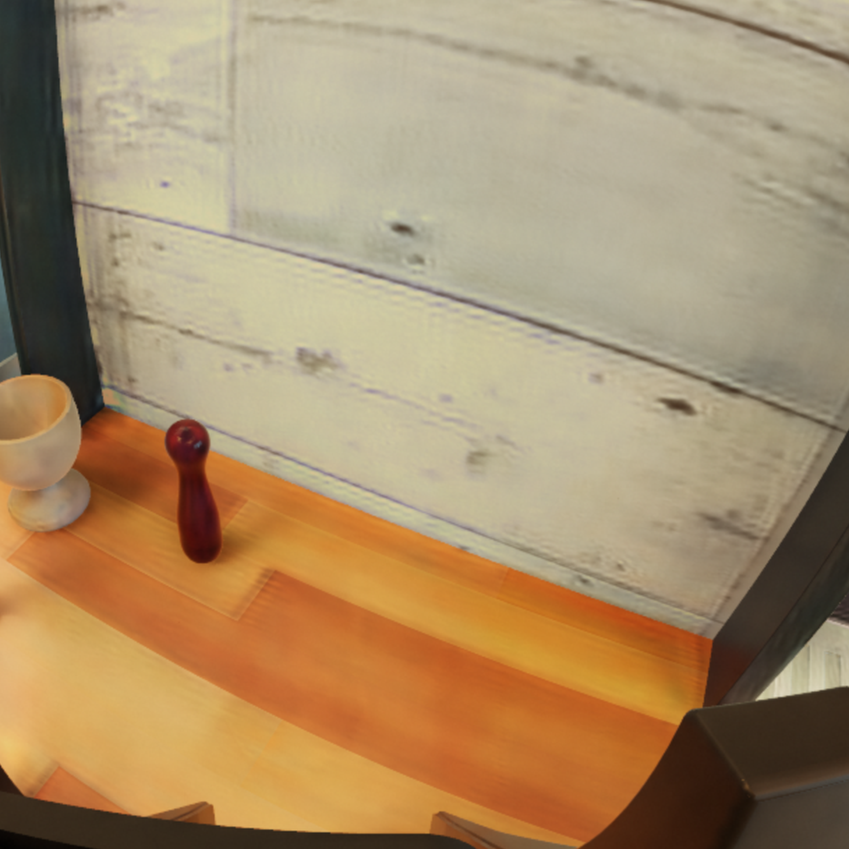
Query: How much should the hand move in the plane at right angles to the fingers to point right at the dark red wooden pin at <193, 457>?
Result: Left: 0.050 m; up: 0.043 m
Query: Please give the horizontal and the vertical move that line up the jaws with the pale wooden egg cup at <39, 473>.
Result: Left: 0.122 m; up: 0.029 m
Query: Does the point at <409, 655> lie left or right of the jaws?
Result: Right
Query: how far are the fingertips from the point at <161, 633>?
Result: 0.140 m
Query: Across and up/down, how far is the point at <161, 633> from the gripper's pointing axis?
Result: Left: 0.069 m; down: 0.029 m
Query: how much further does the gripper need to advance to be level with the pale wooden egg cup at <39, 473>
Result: 0.144 m
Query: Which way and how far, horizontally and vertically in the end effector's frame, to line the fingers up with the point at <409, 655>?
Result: Right: 0.029 m; down: 0.036 m
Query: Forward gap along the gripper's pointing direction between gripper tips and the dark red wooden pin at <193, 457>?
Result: 0.127 m
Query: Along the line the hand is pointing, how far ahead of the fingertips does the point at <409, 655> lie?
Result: 0.116 m
